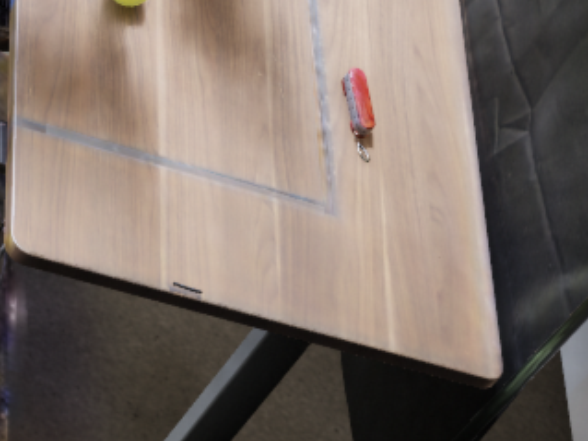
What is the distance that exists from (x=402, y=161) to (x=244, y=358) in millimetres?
413

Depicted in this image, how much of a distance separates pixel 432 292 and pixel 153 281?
17.59 inches

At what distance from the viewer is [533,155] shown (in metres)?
4.11

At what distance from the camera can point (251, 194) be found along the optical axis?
3.92m

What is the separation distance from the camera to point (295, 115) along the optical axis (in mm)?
4066

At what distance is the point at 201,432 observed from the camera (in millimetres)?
4025

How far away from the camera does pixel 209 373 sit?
4.90 m

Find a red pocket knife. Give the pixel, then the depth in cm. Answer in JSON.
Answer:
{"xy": [360, 109], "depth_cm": 409.7}

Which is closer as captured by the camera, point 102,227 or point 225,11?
point 102,227

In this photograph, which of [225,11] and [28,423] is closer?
[225,11]

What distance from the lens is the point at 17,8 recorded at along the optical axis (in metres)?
3.93

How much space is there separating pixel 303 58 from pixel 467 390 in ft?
1.77

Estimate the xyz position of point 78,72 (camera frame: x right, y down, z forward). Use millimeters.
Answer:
(-297, -203, 3909)

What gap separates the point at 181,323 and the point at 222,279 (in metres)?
1.15

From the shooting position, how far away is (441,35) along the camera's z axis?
4329mm

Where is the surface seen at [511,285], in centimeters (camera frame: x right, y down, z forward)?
(31.3, 9.3, 408.9)

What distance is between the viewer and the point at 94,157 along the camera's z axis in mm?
3825
